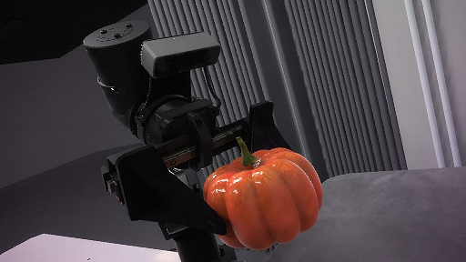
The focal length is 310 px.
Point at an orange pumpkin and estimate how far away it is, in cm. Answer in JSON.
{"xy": [287, 183], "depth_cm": 19.5}
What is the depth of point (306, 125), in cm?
148.1
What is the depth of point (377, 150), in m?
1.311
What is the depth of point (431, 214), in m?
0.468
